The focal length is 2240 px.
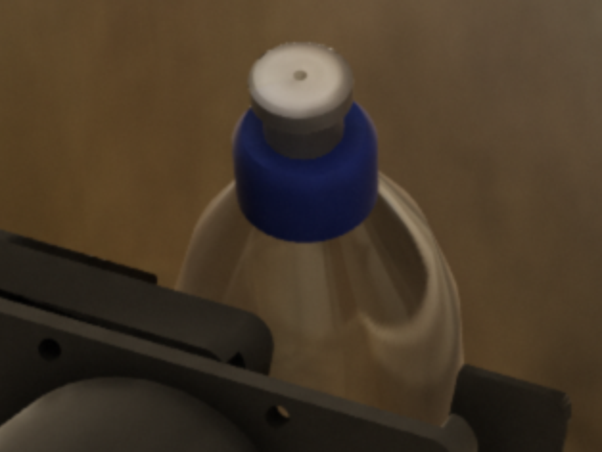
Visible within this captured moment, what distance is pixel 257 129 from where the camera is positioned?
1.320 ft

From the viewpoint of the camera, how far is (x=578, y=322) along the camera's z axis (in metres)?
0.42

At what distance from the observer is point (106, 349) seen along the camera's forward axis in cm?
36.6

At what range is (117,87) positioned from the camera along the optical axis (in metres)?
0.57

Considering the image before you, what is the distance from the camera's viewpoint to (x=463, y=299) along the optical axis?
475 millimetres

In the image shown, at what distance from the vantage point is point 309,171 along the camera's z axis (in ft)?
1.30

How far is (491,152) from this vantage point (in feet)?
1.41

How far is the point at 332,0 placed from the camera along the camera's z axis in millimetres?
479
